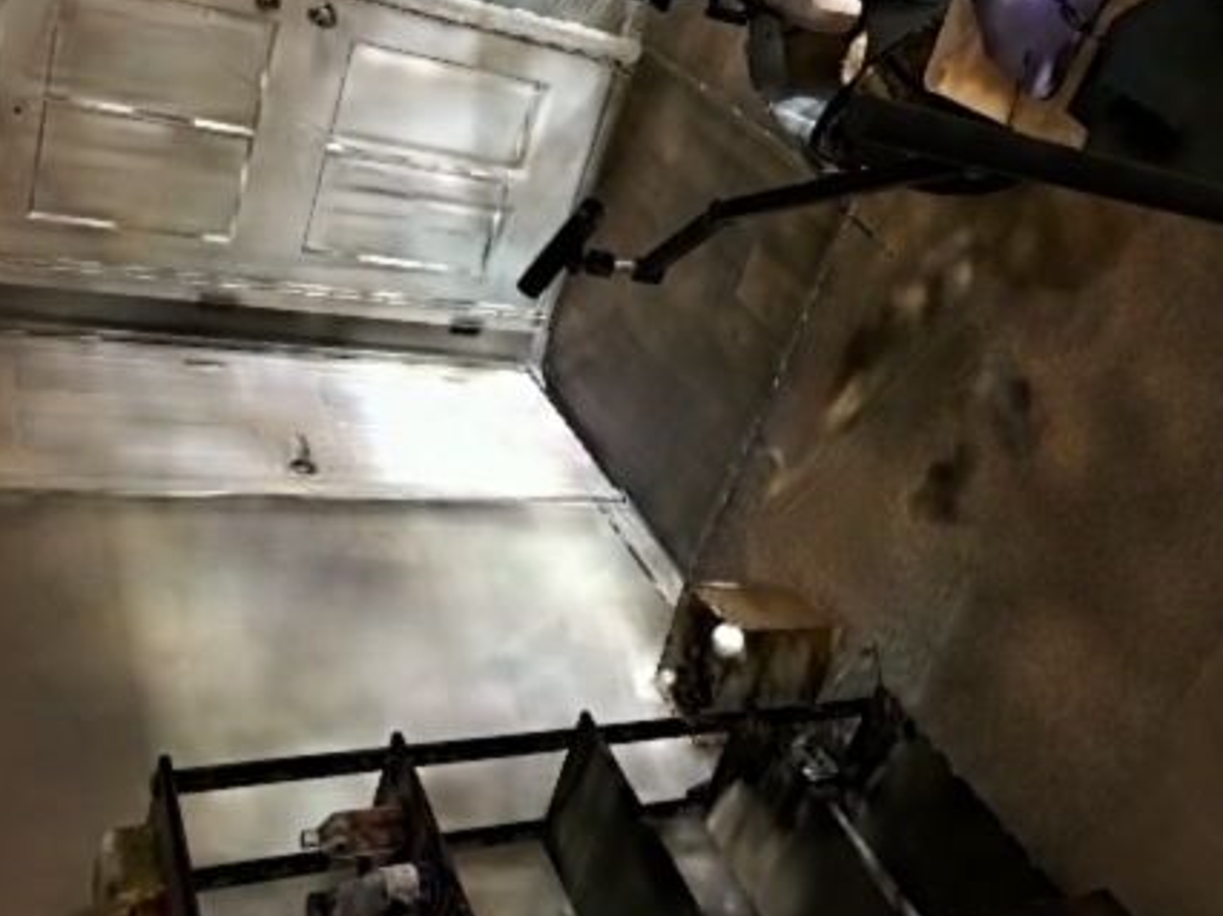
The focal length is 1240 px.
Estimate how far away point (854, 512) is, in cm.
285.8
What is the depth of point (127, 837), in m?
1.794
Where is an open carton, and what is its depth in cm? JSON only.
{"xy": [788, 653], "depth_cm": 279.1}
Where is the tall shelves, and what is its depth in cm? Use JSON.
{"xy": [879, 782], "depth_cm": 264.3}
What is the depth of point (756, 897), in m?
2.389
